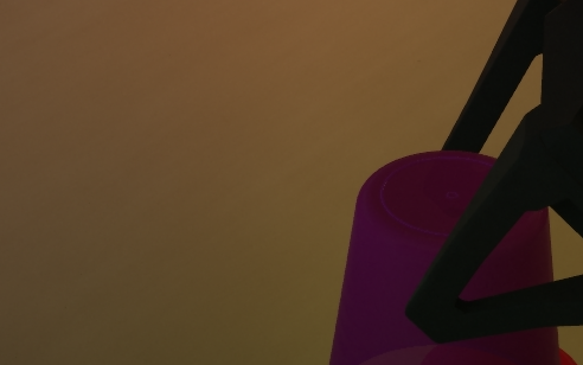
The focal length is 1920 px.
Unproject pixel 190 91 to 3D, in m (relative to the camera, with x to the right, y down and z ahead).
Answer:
(-0.050, -0.045, 0.945)

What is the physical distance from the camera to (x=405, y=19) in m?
1.011

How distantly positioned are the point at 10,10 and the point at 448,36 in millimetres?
232

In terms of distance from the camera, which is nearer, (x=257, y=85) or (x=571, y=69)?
(x=571, y=69)

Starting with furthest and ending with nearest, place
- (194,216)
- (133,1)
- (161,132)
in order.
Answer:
(133,1), (161,132), (194,216)

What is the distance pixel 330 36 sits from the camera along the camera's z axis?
0.994 m

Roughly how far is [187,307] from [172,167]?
0.109 meters

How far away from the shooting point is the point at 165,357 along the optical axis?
2.511 feet

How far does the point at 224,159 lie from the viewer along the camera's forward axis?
0.892 meters

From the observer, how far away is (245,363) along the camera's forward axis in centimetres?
76.2

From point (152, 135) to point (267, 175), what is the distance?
6.5cm

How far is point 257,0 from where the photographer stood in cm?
102.8

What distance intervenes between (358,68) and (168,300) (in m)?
0.216

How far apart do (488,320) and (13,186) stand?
0.390 metres

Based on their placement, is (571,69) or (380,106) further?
(380,106)

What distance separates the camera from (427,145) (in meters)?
0.904

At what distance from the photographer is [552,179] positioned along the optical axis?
0.480 metres

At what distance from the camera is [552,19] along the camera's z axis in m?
0.525

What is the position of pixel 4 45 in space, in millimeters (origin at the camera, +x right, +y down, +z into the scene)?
(-147, -70, 983)

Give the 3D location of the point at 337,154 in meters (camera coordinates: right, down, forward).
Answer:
(0.021, -0.013, 0.896)

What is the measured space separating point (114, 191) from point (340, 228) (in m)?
0.106

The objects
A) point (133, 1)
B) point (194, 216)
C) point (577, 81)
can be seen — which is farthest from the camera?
point (133, 1)
